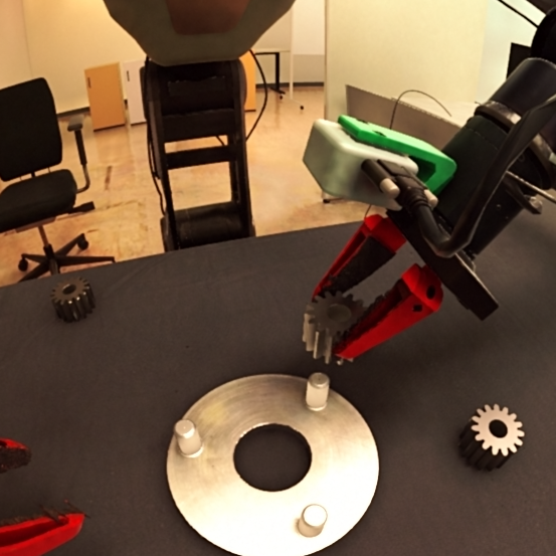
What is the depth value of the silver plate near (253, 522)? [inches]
7.4
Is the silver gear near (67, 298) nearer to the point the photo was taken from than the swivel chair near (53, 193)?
Yes.
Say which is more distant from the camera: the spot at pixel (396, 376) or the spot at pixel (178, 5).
spot at pixel (178, 5)
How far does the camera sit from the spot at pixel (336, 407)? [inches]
10.1
